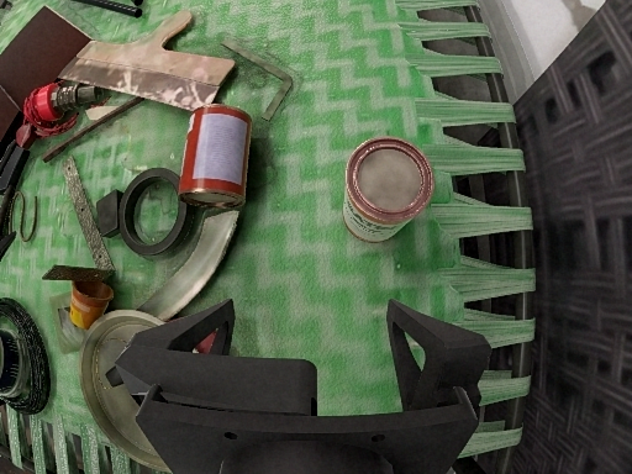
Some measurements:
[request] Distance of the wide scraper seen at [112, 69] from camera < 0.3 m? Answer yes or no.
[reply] No.
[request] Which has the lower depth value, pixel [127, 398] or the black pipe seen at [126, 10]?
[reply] Pixel [127, 398].
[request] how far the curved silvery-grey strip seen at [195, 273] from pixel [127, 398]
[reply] Approximately 0.198 m.
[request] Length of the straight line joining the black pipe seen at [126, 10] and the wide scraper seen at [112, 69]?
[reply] Approximately 0.153 m.
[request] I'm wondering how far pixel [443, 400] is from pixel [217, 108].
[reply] Approximately 0.319 m.
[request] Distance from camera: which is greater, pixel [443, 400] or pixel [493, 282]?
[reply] Pixel [493, 282].
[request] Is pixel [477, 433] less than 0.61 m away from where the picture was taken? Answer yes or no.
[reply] Yes.
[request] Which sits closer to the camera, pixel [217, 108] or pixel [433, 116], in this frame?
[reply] Pixel [217, 108].
